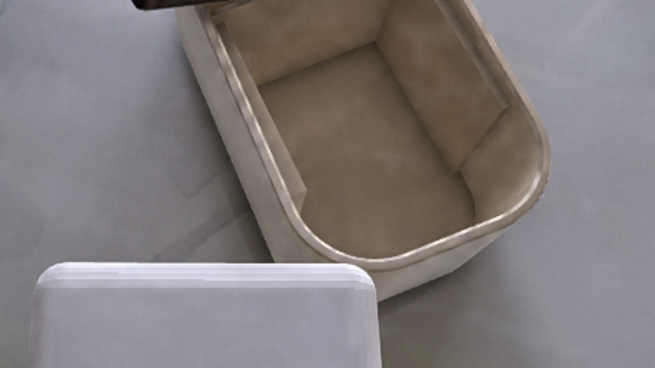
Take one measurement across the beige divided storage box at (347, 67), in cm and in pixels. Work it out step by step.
Physical size ~ 14.2 cm
Opposite edges: (216, 124), (477, 12)
Size in pixels = sqrt((477 - 216)**2 + (124 - 12)**2) = 284 px
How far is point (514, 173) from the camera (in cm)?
33.1
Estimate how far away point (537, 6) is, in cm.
43.9
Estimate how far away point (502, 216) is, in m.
0.29
